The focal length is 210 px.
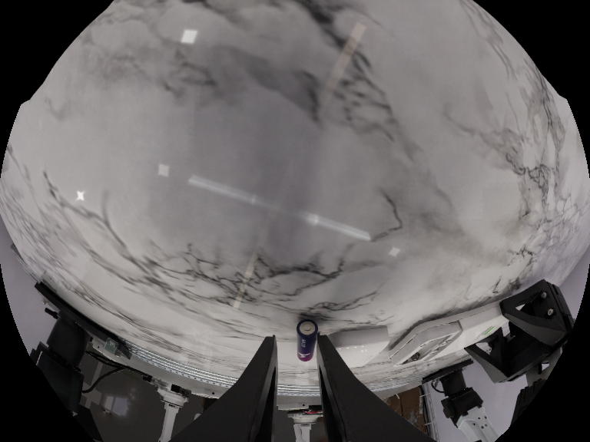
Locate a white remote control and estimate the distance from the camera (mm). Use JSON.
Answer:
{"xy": [489, 319], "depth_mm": 91}

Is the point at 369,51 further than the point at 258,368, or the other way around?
the point at 258,368

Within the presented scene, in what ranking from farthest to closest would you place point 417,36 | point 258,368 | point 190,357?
point 190,357, point 258,368, point 417,36

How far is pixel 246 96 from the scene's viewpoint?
0.039 meters

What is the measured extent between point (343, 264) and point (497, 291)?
0.149m

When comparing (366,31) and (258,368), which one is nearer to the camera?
(366,31)

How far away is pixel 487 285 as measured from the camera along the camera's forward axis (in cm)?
8.8

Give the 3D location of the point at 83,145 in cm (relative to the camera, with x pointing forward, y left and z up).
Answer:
(4.0, 7.4, 2.6)

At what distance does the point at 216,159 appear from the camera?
1.88 inches

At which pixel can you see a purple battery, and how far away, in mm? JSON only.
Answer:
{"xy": [307, 332], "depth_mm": 85}

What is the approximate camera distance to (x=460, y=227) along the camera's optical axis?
60 mm

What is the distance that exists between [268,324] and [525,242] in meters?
0.162

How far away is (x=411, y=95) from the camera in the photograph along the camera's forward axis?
3.7cm

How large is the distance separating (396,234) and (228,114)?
0.197 ft

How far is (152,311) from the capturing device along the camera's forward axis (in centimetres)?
9.9

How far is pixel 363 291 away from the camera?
79 mm

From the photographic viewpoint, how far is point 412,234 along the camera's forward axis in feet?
0.202

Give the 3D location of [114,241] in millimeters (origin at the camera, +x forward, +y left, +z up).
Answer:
(65, 79, -9)

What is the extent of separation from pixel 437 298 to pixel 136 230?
0.145 m
